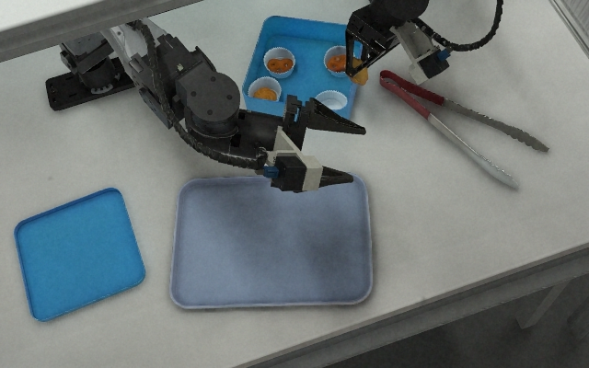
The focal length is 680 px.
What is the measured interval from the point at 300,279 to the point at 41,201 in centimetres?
46.3

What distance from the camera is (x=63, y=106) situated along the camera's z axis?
1228 mm

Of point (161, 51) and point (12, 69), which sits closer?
point (161, 51)

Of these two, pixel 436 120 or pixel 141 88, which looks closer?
pixel 141 88

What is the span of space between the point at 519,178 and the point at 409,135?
19.1 cm

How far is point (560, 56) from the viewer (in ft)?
3.951

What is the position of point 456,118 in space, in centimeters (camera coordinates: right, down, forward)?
(27.5, -11.2, 116.2)

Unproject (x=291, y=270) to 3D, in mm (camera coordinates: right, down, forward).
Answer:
(-5, 134, 1055)

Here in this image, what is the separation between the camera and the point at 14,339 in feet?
3.419

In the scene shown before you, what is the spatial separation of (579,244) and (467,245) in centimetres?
16.7

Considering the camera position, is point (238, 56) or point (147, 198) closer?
point (147, 198)

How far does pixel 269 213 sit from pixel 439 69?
1.162ft

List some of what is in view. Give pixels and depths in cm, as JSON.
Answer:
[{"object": "blue lid", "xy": [81, 274], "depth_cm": 108.3}, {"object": "purple tray", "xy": [306, 259], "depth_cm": 106.1}, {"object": "paper cup", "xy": [331, 51], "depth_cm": 122.8}]

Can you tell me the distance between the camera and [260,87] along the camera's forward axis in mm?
1209

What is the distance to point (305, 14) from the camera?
129.8 centimetres

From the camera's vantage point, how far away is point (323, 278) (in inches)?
41.13

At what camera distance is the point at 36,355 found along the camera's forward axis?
3.371 feet

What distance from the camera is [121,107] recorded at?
123.1 centimetres
